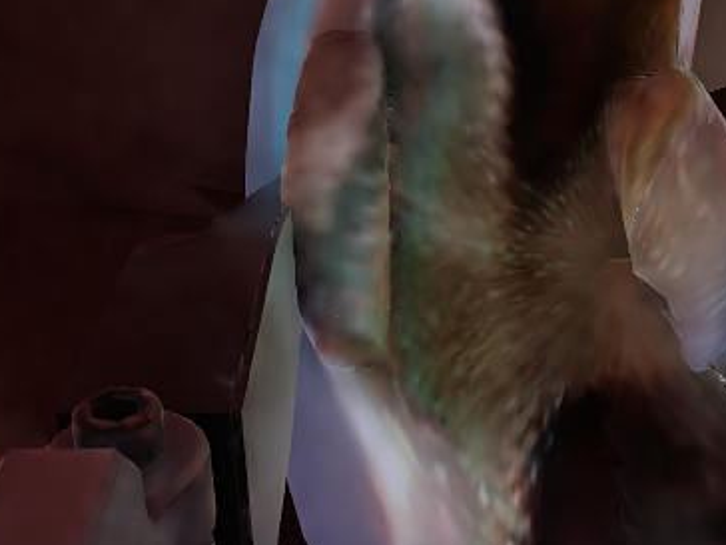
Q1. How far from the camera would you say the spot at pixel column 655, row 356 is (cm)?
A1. approximately 10.2 centimeters

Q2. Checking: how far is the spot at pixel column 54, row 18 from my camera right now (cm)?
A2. approximately 16.4 centimeters

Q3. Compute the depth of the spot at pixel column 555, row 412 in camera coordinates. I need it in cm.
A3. approximately 11.5 centimeters

